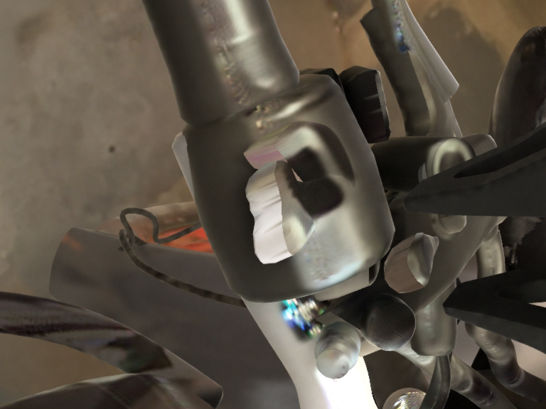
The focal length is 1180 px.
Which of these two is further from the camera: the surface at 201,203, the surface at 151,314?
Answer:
the surface at 151,314
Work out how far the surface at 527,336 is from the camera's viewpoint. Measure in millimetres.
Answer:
313mm
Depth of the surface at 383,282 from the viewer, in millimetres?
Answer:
363mm
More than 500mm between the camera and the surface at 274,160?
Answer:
no
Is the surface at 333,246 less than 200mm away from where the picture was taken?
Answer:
no
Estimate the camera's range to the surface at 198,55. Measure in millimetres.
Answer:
327mm
